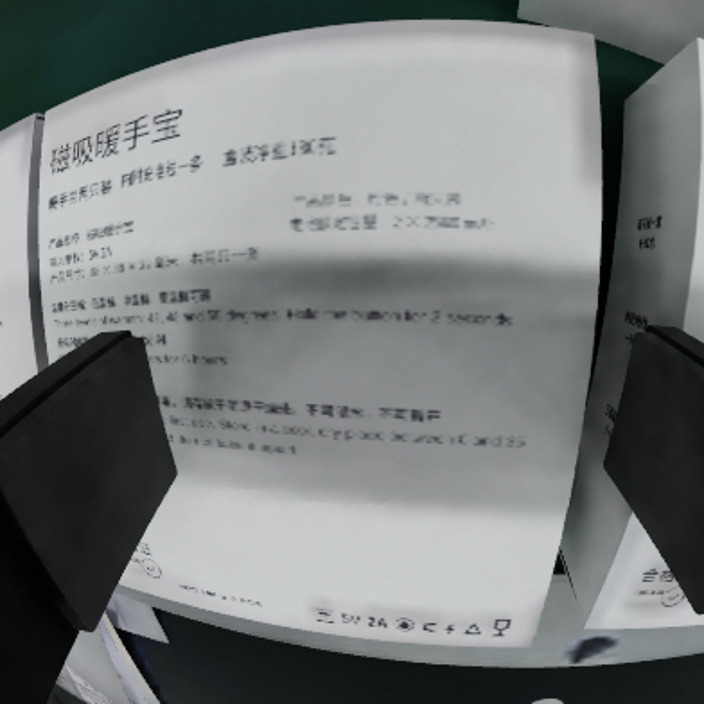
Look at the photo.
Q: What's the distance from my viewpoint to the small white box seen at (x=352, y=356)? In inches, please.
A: 3.0 inches
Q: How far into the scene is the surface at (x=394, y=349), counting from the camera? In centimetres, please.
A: 7.4 centimetres
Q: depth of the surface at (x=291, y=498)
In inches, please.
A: 3.3 inches
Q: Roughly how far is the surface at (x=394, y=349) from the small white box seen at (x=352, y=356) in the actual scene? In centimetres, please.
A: 0.7 centimetres
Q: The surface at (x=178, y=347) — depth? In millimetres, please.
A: 83 millimetres
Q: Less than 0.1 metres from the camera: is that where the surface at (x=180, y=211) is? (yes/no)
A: yes
